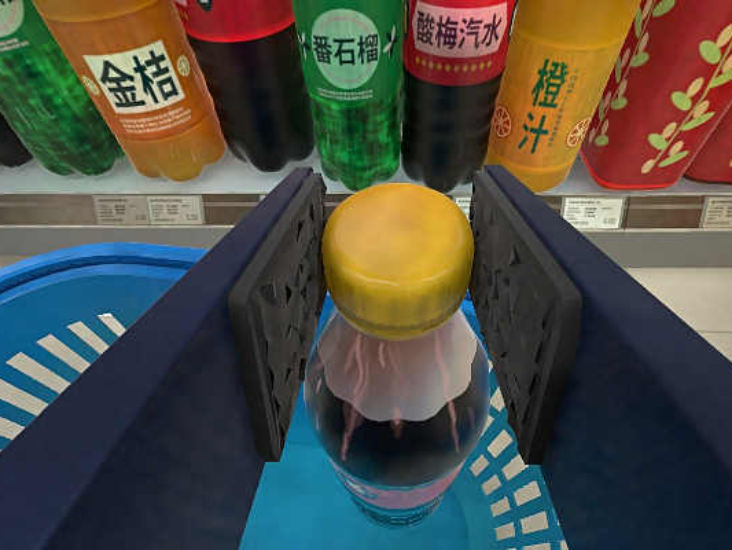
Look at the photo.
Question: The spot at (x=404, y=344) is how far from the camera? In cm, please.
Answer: about 9 cm

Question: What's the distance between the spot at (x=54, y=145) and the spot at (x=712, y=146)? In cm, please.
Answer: about 66 cm

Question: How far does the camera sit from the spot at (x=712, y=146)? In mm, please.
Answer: about 392 mm

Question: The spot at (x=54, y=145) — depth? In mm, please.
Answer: about 436 mm

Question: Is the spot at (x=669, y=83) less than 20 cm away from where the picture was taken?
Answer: no

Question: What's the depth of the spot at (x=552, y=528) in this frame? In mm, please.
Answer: about 249 mm

